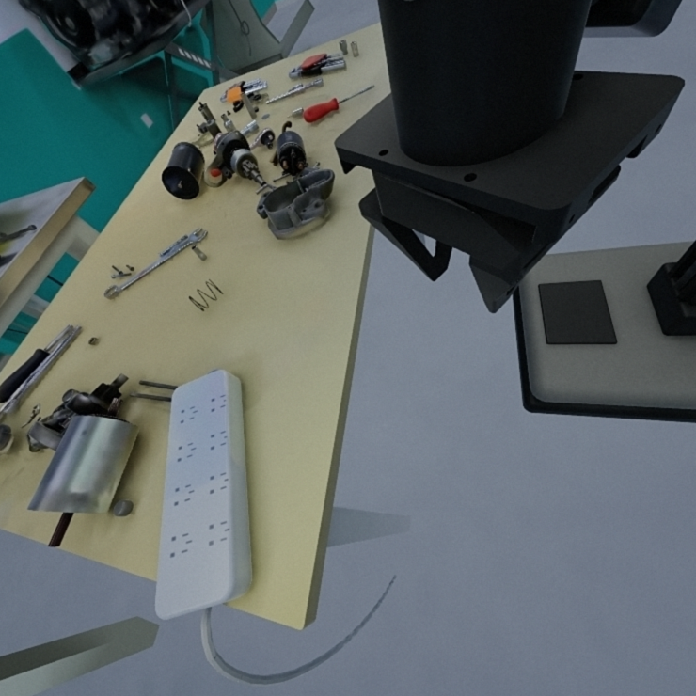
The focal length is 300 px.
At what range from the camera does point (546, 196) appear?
8.6cm

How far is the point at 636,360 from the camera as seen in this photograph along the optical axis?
718 mm

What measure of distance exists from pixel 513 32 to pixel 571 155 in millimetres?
36

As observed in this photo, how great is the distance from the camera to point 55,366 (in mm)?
494

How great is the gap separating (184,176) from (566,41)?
27.30 inches

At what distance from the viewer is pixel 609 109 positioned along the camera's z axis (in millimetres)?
94

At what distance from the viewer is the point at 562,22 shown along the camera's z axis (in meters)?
0.07

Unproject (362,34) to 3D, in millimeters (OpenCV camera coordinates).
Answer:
(38, -813, 787)

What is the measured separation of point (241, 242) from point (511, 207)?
1.597 feet

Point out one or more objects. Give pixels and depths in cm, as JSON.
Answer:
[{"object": "grey cast drive housing", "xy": [300, 205], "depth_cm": 44.3}, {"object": "black handled driver", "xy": [0, 396], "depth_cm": 47.1}, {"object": "silver motor component", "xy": [92, 468], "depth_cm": 30.5}, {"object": "white power strip", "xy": [208, 503], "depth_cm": 26.9}, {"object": "pinion drive", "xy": [237, 146], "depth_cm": 57.7}]

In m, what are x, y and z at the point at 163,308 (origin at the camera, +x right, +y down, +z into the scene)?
(-0.291, -0.062, 0.479)

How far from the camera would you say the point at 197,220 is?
22.91 inches

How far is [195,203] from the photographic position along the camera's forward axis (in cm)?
62.0

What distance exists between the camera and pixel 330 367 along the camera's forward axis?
332mm

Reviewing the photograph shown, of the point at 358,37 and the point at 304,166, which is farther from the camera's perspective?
the point at 358,37

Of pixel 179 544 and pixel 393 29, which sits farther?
pixel 179 544

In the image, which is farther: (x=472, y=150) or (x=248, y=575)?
(x=248, y=575)

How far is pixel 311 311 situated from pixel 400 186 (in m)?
0.27
